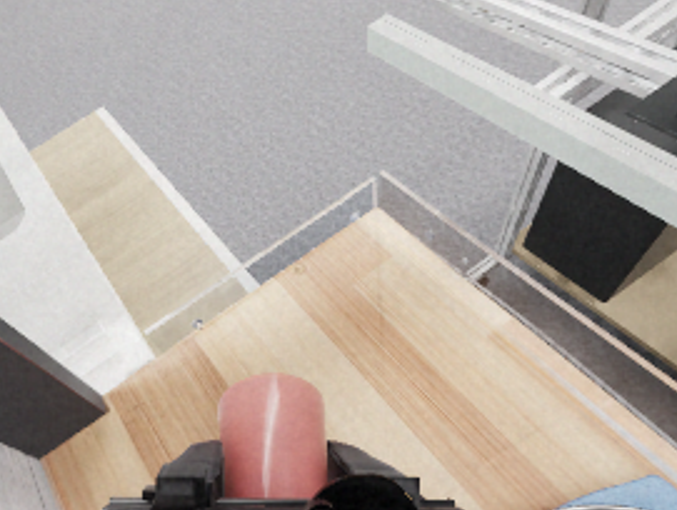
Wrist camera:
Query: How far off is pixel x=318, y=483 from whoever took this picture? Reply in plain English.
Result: Pixel x=318, y=483 is at a depth of 14.3 centimeters.
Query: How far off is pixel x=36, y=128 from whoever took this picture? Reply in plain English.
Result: Pixel x=36, y=128 is at a depth of 145.5 centimeters.
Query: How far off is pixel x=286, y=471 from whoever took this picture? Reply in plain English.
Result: Pixel x=286, y=471 is at a depth of 13.9 centimeters.
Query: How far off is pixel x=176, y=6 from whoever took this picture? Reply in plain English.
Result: Pixel x=176, y=6 is at a depth of 178.7 centimeters.
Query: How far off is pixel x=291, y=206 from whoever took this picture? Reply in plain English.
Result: Pixel x=291, y=206 is at a depth of 115.9 centimeters.
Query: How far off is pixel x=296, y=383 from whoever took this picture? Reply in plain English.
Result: Pixel x=296, y=383 is at a depth of 16.9 centimeters.
